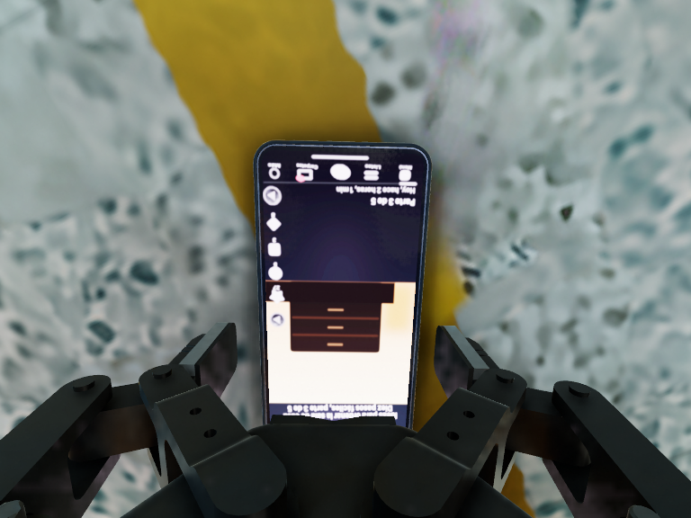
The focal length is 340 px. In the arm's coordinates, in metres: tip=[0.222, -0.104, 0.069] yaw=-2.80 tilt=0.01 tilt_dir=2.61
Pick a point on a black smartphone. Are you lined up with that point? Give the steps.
Black smartphone: pixel (317, 233)
Going straight down, the gripper lands at: (336, 330)
Gap right in the image ≈ -0.009 m
Gap up in the image ≈ 0.046 m
Image right, in the arm's axes = (cos(yaw), sin(yaw)) = (cos(-2.80), sin(-2.80)) = (-0.942, -0.335)
Image up, in the arm's axes = (-sin(yaw), cos(yaw)) = (0.335, -0.942)
Move = gap right * image right + gap up * image up = -0.009 * (-0.942, -0.335) + 0.046 * (0.335, -0.942) = (0.024, -0.040) m
Target = tip + move = (0.222, -0.104) + (0.024, -0.040) = (0.246, -0.144) m
Distance to move = sqrt(0.024^2 + (-0.040)^2) = 0.047 m
Lined up (within 0.02 m)? 0.047 >= 0.02, so no
